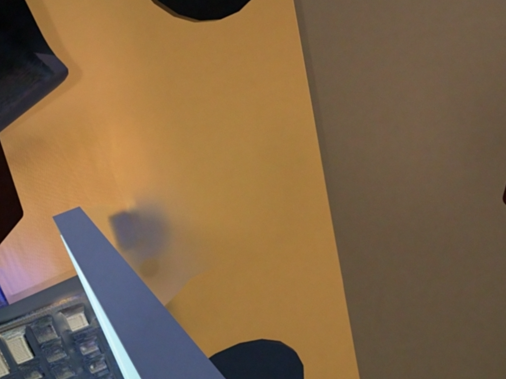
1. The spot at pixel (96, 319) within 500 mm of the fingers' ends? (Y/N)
Y
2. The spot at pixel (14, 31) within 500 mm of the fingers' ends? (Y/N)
Y
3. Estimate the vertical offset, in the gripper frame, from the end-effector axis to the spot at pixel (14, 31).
down 16 mm
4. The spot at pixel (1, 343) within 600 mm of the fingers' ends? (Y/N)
Y
